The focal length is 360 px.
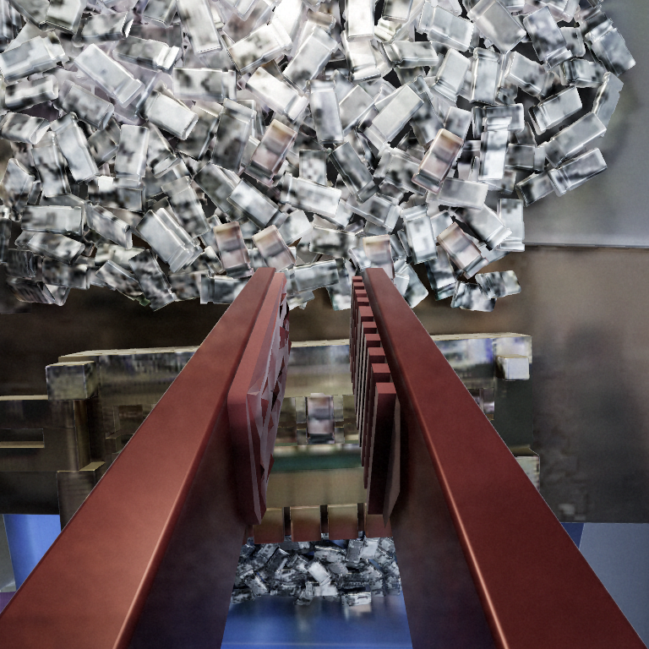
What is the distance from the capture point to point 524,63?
111mm

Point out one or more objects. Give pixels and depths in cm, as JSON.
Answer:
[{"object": "silvery rectangular block", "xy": [551, 46], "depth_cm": 10.9}]

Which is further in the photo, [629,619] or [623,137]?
[629,619]

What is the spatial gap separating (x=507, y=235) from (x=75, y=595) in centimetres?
12.2

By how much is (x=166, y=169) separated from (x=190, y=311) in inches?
1.79

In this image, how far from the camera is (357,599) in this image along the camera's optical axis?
20.4 centimetres

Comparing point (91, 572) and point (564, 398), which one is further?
point (564, 398)

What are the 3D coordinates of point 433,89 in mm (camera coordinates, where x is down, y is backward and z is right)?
(-69, -105, 32)

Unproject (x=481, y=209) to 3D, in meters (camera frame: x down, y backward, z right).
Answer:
(-0.035, -0.109, 0.048)

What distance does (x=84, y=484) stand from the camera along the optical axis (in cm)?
10.6

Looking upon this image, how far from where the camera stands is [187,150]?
0.103m

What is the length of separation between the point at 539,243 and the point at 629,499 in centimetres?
10.0

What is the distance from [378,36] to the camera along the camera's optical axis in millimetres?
110

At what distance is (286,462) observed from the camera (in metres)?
0.112

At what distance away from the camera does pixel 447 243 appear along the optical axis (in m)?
0.113

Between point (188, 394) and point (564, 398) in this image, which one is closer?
point (188, 394)

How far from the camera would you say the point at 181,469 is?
28 millimetres

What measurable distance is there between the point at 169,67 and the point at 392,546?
0.236m
